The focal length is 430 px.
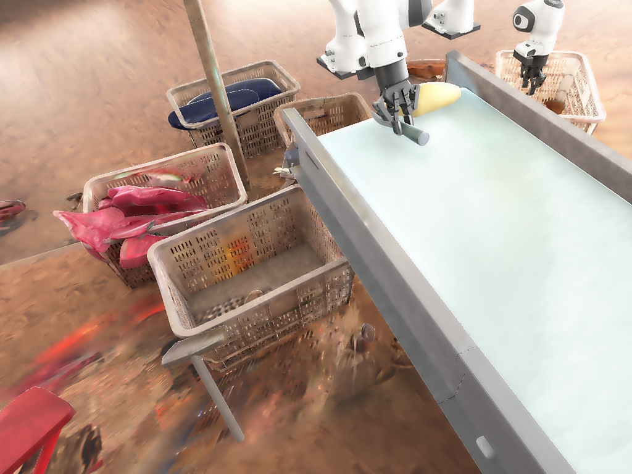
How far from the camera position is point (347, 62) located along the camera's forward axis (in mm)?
1711

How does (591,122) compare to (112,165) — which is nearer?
(591,122)

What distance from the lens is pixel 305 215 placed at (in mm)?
1474

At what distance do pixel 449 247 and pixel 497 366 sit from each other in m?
0.260

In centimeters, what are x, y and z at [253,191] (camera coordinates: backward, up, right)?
(-182.1, 19.6, -26.5)

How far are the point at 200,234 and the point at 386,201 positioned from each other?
2.070 ft

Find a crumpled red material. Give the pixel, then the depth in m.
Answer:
[118,223], 1.369 m

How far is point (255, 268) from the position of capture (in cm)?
150.8

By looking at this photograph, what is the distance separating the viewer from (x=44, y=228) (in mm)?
1776

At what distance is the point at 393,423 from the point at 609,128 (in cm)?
166.1

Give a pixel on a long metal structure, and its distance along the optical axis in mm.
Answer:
(613, 175), 925 mm

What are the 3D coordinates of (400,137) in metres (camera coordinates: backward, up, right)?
(-1.140, 0.265, 0.227)

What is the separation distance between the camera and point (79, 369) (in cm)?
131.6

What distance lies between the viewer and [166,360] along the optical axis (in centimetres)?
101.0

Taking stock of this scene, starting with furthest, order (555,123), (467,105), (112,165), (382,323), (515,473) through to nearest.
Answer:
(112,165)
(382,323)
(467,105)
(555,123)
(515,473)

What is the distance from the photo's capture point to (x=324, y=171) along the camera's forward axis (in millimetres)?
1008

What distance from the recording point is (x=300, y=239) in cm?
155.3

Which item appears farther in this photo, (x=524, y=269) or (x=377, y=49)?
(x=377, y=49)

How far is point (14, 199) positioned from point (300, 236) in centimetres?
137.6

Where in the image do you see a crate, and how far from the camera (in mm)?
[310, 284], 1189 mm
